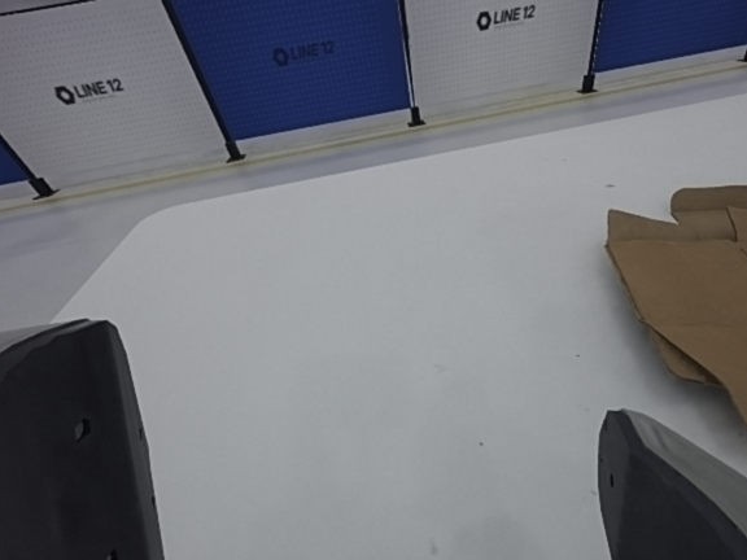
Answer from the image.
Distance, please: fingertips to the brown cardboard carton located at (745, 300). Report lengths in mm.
220 mm
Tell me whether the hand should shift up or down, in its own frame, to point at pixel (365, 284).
Down
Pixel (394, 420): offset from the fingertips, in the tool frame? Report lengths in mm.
Left by 9 mm, down by 68 mm, forward by 105 mm
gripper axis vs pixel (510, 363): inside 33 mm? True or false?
False
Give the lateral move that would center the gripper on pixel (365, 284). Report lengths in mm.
Left by 38 mm
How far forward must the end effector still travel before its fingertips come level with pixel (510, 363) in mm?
129 mm
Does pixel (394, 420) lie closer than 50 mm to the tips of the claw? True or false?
False
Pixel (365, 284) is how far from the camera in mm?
285 mm
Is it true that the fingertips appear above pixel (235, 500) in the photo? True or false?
True
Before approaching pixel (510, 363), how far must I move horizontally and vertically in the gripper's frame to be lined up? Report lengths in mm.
Right by 58 mm, down by 47 mm
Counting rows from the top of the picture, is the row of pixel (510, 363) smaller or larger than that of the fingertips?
Smaller
